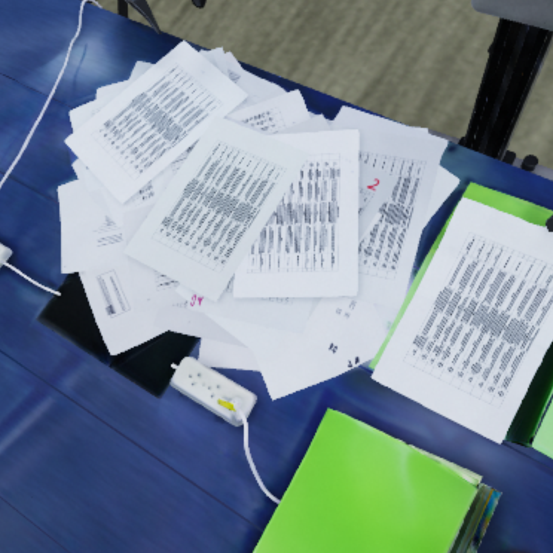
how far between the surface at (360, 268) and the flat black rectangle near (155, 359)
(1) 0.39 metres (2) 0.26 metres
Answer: 1
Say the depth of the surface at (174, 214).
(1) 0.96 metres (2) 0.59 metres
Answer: 1
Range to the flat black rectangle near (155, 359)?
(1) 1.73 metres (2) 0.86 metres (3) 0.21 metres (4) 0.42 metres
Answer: 2
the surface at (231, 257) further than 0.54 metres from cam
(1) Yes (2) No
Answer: 1
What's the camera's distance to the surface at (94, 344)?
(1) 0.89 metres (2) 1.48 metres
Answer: 1
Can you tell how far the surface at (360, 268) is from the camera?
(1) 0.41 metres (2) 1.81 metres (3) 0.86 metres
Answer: 3
